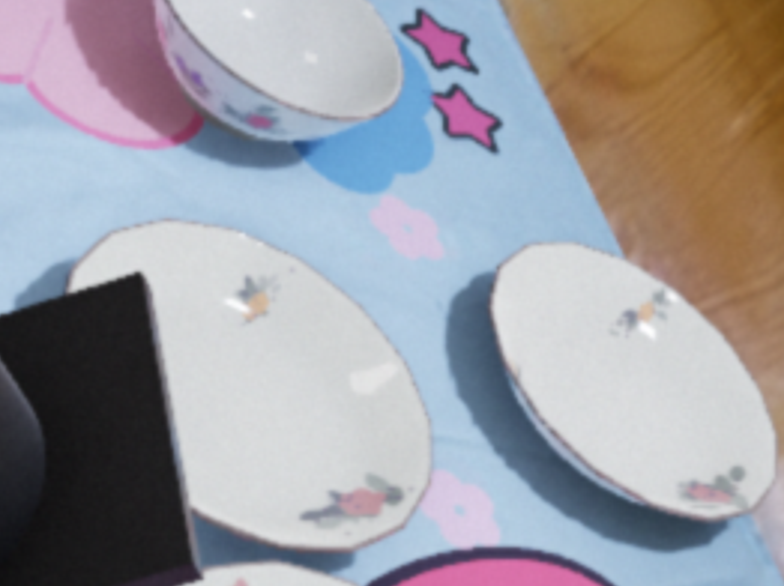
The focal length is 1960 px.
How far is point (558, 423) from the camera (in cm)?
62.6
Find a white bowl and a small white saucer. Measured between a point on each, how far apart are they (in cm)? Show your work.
White bowl: at (249, 70), depth ≈ 65.4 cm
Small white saucer: at (579, 327), depth ≈ 66.7 cm
Gap across the image ≈ 14.0 cm
Depth gap = 66.7 − 65.4 = 1.3 cm
Straight-line distance = √(gap across the image² + depth gap²) = √(14.0² + 1.3²) = 14.1 cm
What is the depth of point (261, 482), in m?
0.54
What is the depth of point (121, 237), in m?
0.55
